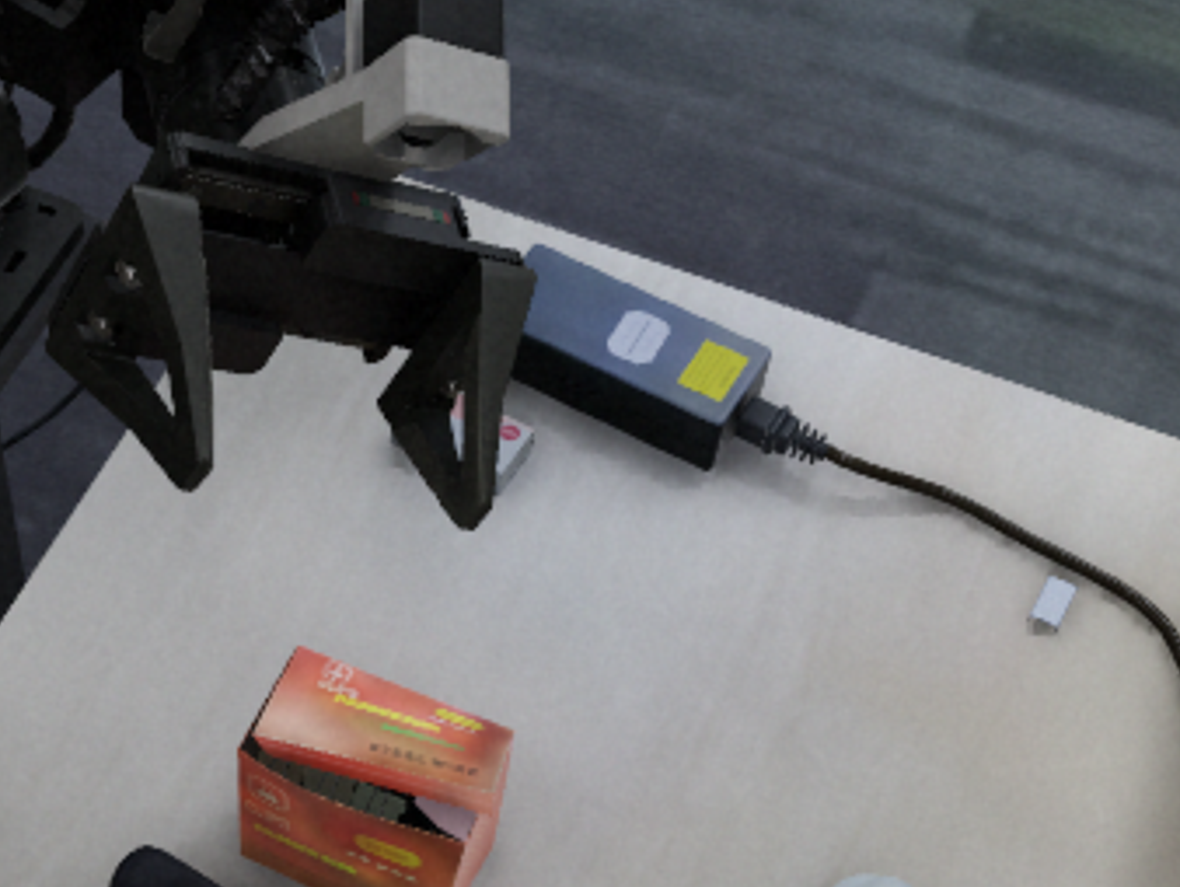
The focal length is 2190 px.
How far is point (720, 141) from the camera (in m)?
2.137
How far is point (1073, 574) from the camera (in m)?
0.953
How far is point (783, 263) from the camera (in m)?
2.053
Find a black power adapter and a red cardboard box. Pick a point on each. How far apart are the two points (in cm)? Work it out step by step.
Black power adapter: at (619, 371), depth ~ 96.0 cm
Red cardboard box: at (371, 742), depth ~ 79.6 cm
Gap in the image plane ~ 19.5 cm
Depth gap = 96.0 - 79.6 = 16.4 cm
Total distance = sqrt(gap in the image plane**2 + depth gap**2) = sqrt(19.5**2 + 16.4**2) = 25.5 cm
